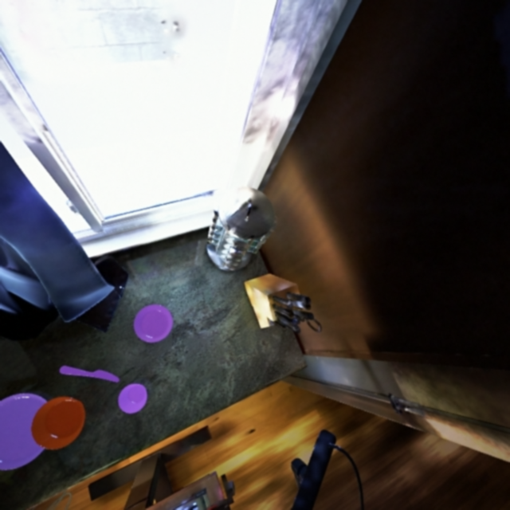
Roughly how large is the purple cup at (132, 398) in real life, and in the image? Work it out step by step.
Real size ≈ 8.8 cm
Edges: (132, 384), (132, 412)
Apparent size = 412 - 384 = 28 px
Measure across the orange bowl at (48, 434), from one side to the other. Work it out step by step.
Real size ≈ 12.0 cm
Edges: (41, 406), (74, 439)
Apparent size = sqrt((74 - 41)^2 + (439 - 406)^2) = 47 px
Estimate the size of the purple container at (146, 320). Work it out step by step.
Real size ≈ 11.9 cm
Edges: (140, 310), (166, 336)
Apparent size = sqrt((166 - 140)^2 + (336 - 310)^2) = 37 px
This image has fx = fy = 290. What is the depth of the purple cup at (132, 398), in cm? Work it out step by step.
Depth = focal length * real size / apparent size = 290 * 8.8 / 28 = 91.1 cm
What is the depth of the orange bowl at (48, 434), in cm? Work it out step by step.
Depth = focal length * real size / apparent size = 290 * 12.0 / 47 = 74.0 cm
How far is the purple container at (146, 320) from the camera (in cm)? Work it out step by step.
Depth = focal length * real size / apparent size = 290 * 11.9 / 37 = 93.3 cm
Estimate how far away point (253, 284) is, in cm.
101.6
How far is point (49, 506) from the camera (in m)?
1.46
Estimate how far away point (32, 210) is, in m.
0.51
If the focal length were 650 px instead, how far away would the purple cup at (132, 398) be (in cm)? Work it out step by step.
Depth = focal length * real size / apparent size = 650 * 8.8 / 28 = 204.3 cm
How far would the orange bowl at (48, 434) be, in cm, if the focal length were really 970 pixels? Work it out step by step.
Depth = focal length * real size / apparent size = 970 * 12.0 / 47 = 247.7 cm
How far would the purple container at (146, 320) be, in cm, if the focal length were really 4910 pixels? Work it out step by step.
Depth = focal length * real size / apparent size = 4910 * 11.9 / 37 = 1579.2 cm
